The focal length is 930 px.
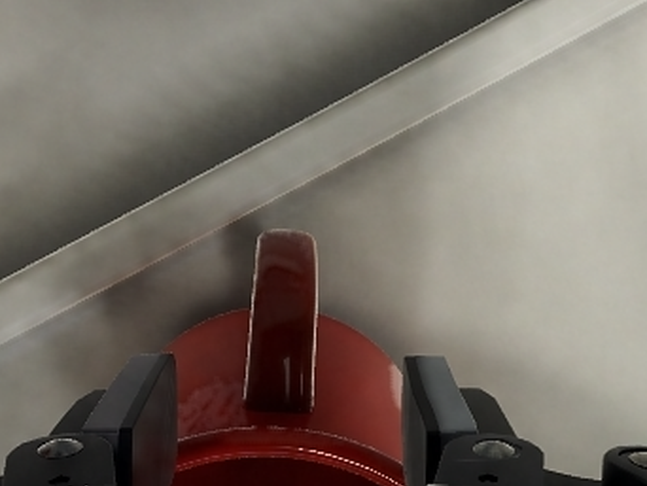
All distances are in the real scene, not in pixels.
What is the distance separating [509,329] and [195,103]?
0.10 meters

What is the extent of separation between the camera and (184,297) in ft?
0.81

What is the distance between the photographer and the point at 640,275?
0.821 ft

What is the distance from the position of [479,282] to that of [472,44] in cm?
7.1

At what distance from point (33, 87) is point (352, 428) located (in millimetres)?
119

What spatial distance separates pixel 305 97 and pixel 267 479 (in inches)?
4.14

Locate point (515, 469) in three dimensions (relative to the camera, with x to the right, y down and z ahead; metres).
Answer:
(0.022, 0.026, 0.111)

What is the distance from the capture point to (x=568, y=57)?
0.23 m

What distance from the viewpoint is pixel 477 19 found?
233 millimetres

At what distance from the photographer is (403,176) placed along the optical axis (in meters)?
0.24

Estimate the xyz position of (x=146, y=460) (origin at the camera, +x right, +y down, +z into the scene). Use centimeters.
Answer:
(-2.6, 3.1, 13.7)

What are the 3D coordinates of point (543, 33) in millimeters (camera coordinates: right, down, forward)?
(49, -47, 205)

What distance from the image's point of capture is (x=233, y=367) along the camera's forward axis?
0.691 ft

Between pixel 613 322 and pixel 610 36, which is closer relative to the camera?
pixel 610 36

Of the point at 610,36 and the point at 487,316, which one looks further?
the point at 487,316

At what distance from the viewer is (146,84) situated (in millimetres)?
236

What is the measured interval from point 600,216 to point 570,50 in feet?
0.15

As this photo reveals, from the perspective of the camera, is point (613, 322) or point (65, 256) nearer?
point (65, 256)

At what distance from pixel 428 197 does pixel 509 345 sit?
48mm

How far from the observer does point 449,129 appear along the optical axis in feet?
0.77

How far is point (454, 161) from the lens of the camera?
0.24 meters
